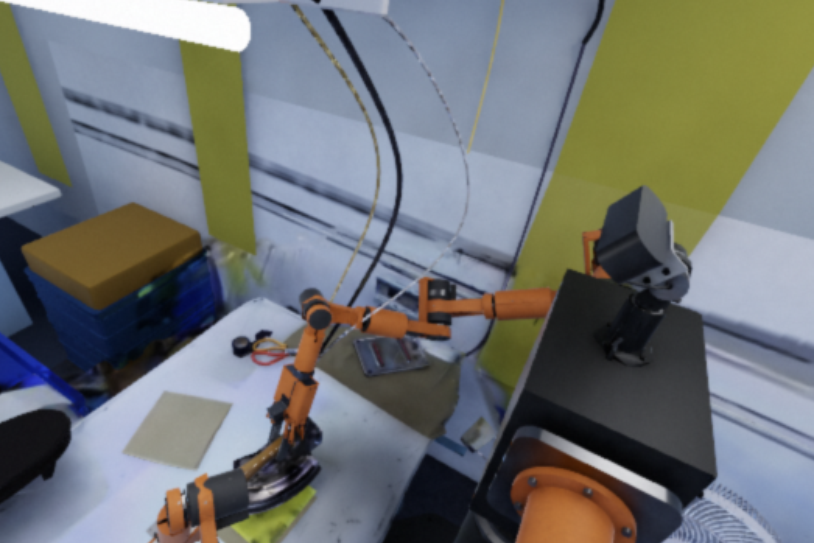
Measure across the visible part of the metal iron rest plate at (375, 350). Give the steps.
Real span ~ 21.9 cm
Opposite edges: (358, 359), (423, 348)
Span in pixels = sqrt((423 - 358)**2 + (359 - 348)**2) = 66 px
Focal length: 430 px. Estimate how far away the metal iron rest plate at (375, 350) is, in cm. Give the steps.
Depth = focal length * real span / span in pixels = 430 * 21.9 / 66 = 142.7 cm
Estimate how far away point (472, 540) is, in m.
0.798
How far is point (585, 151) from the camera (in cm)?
106.0
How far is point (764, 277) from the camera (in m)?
0.992
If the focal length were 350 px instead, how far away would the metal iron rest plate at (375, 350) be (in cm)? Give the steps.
Depth = focal length * real span / span in pixels = 350 * 21.9 / 66 = 116.1 cm
